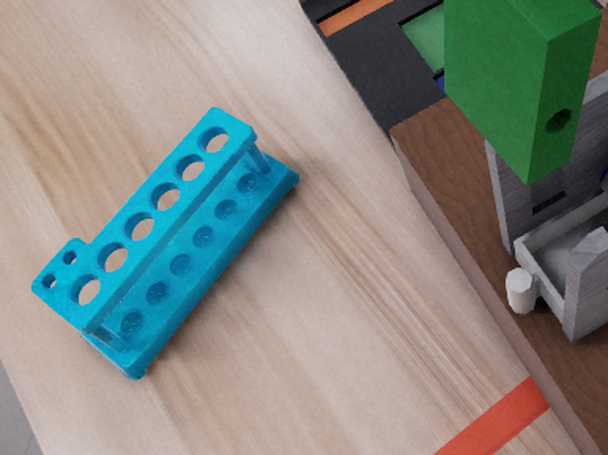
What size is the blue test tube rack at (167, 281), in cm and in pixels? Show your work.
True size: about 14.8 cm
Opposite edges: (80, 336), (256, 134)
Size in pixels = sqrt((256 - 80)^2 + (336 - 134)^2) = 268 px
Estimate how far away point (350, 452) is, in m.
0.439
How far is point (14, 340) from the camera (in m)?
0.511
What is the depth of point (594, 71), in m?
0.439
